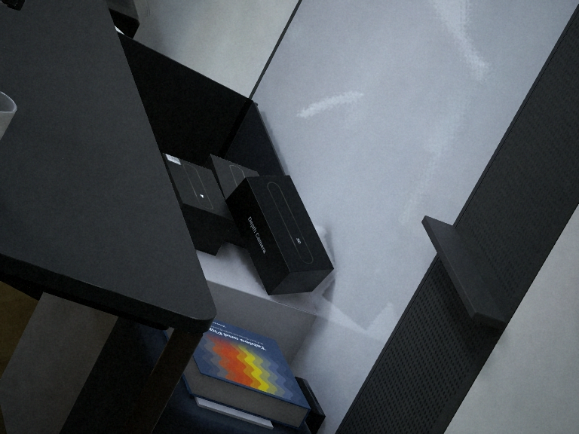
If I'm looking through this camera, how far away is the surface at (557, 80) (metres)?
Approximately 3.01m
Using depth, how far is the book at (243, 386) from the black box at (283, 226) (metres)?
Approximately 0.42m
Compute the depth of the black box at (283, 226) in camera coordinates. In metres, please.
Approximately 3.53m
